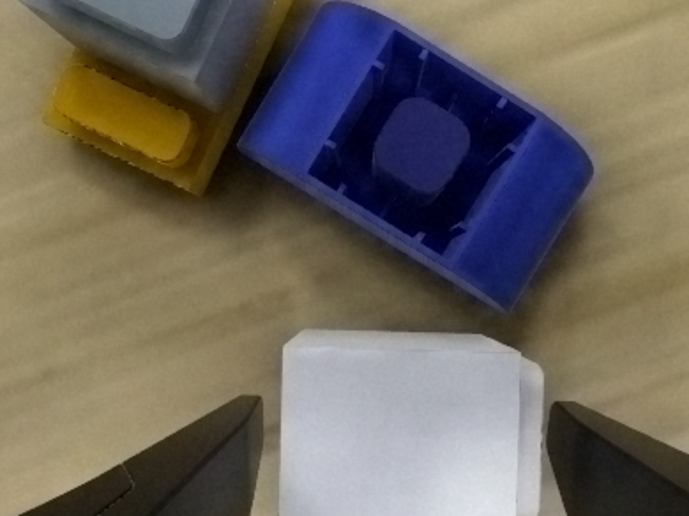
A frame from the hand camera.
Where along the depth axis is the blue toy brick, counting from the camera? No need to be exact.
about 12 cm
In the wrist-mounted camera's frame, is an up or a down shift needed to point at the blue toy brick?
up
